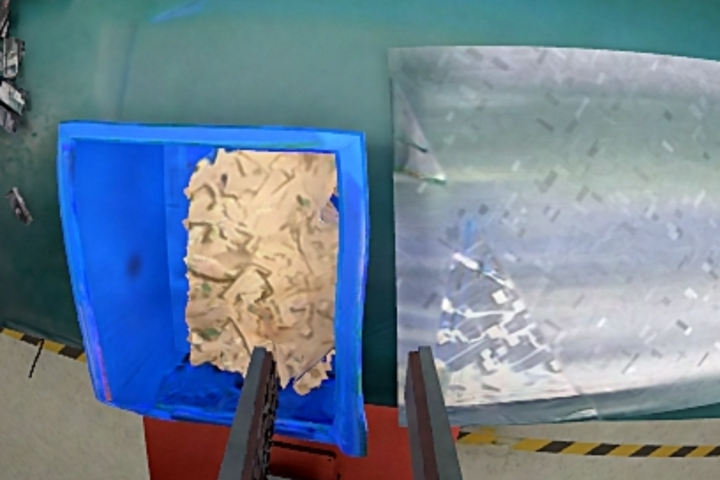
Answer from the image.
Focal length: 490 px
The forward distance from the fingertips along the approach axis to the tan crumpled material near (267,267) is 0.07 meters.
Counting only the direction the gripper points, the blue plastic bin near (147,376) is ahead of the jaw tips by 0.04 meters.
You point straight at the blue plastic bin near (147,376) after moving 0.09 meters to the left and 0.05 meters down.
